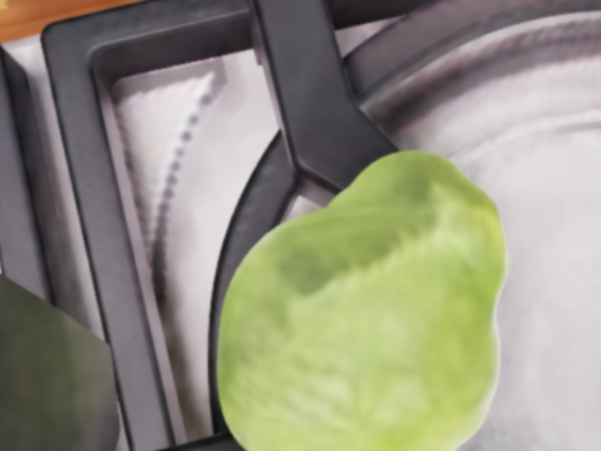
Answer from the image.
How much further away from here is the spot at [277, 14] than the spot at [19, 387], in cm? Reply in plain English.
I'd say 5.4 cm.
Checking: how far is the spot at [3, 70] from my camera right now, in cm? Reply in plain English.
It's roughly 13.9 cm from the lens.
What's the depth of the green vegetable at [372, 387] in this frame, in cm? Reply in plain English.
Somewhere near 8.9 cm.
Does the gap between the lens and the spot at [228, 344] exceed 6 cm? (yes/no)
yes
Any idea how far the spot at [373, 63] is from the green vegetable at [372, 387], in cm? Reply in plain English.
They're about 5.7 cm apart.
In the actual world, the spot at [3, 70] is how far from the spot at [353, 35], in cm? Reply in plain English.
approx 5.1 cm
